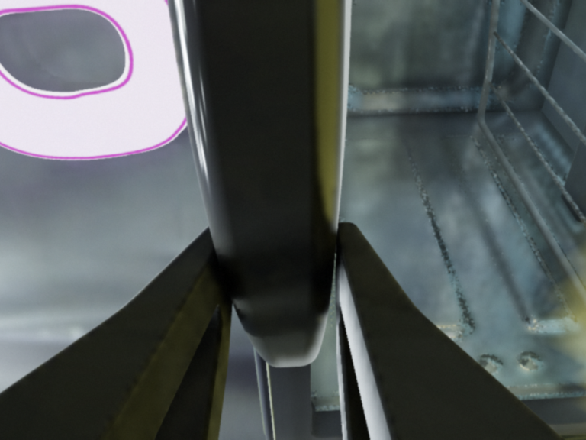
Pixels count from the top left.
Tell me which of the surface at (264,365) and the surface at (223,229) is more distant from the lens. the surface at (264,365)
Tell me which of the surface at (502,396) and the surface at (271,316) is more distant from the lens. the surface at (271,316)
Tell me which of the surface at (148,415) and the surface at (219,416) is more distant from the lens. the surface at (219,416)
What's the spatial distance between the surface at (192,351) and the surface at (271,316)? 2.1 centimeters
